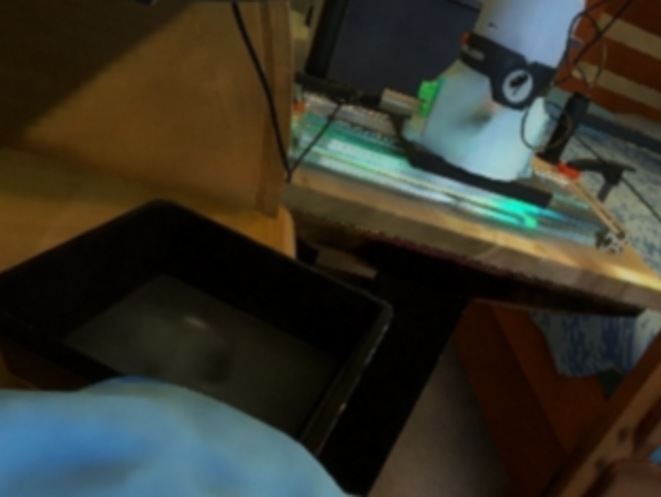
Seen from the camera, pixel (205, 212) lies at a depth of 55 centimetres.
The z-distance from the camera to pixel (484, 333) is 178 centimetres.
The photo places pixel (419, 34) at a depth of 107 centimetres.
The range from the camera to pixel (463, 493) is 146 centimetres.
